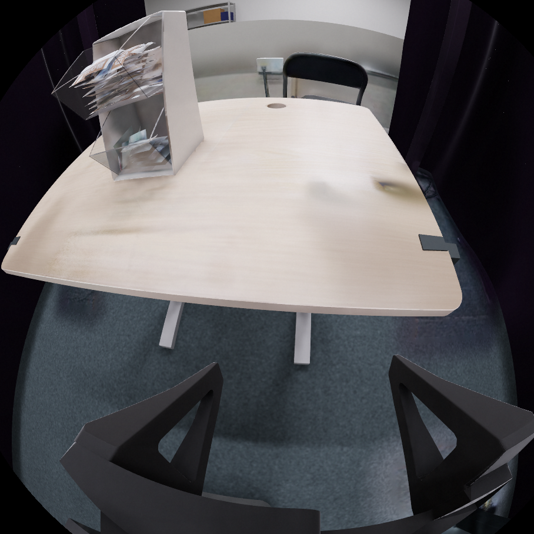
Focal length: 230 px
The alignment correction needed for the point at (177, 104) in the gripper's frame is 18cm to the left and 23cm up.
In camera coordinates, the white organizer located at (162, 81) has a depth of 19cm.
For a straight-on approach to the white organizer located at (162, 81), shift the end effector 18cm to the left and 25cm up.
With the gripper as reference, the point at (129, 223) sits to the left.
